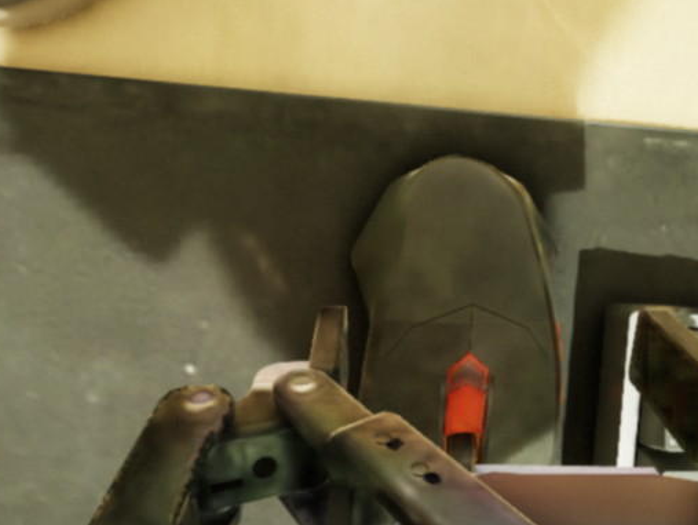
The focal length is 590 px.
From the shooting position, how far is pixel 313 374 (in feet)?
0.387

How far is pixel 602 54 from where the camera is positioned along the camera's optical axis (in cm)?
20.8

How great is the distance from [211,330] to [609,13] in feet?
0.592

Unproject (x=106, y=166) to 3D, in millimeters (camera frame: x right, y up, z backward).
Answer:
(-86, 34, -210)

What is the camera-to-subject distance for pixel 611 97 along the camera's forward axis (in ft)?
0.684

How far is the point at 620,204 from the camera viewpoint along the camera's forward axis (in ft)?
0.683

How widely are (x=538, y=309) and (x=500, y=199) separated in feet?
0.118

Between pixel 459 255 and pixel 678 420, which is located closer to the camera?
pixel 678 420

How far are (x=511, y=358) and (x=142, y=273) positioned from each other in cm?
13.0

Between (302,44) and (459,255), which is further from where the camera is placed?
(302,44)

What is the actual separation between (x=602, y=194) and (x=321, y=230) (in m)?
0.100

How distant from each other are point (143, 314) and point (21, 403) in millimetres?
56

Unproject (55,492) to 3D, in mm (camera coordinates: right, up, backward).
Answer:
(-108, -84, -218)

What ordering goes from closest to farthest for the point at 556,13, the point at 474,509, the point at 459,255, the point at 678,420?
the point at 474,509 < the point at 678,420 < the point at 459,255 < the point at 556,13

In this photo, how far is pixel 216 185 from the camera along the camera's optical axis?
21.0 centimetres

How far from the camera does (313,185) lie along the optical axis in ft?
0.687

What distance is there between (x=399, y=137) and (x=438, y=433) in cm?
10.1

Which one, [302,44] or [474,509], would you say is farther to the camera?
[302,44]

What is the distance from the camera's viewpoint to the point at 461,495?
0.080 metres

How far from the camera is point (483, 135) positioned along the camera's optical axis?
20.7cm

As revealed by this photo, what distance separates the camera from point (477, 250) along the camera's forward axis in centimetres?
17.4

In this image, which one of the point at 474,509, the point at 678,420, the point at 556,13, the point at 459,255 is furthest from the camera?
the point at 556,13

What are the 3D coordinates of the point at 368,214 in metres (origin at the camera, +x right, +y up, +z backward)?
(0.007, 0.017, -0.210)
